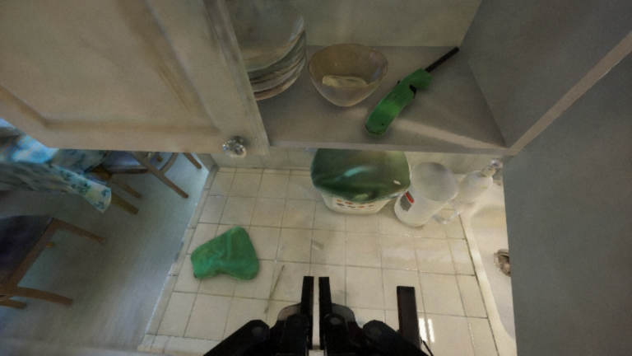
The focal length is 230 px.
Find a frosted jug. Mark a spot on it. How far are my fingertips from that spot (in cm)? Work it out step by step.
Where the fingertips would meet: pixel (316, 289), depth ≈ 16.0 cm
Frosted jug: pixel (422, 206), depth ≈ 65.9 cm
Forward = object depth - fingertip depth = 65.9 - 16.0 = 49.9 cm
Right of the fingertips ≈ 30.4 cm
Down from the fingertips ≈ 0.4 cm
Distance = √(forward² + right² + down²) = √(49.9² + 30.4² + 0.4²) = 58.4 cm
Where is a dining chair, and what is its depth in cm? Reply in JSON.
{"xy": [22, 250], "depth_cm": 127.0}
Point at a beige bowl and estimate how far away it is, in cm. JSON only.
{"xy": [331, 65], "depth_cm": 41.2}
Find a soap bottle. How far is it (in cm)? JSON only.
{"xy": [484, 181], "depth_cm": 73.2}
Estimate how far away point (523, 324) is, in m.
0.232
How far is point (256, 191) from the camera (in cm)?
88.9
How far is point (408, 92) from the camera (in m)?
0.381
